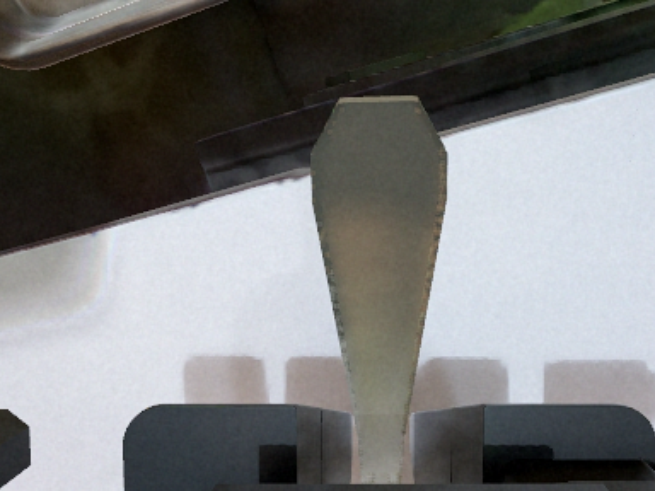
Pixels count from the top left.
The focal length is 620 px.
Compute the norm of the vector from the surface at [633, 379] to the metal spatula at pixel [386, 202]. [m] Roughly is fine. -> 0.19 m
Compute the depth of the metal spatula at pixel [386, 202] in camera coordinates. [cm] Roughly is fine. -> 8 cm
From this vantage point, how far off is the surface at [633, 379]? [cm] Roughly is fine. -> 23 cm
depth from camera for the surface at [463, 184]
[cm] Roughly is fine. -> 22 cm
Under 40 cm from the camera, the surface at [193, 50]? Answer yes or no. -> No
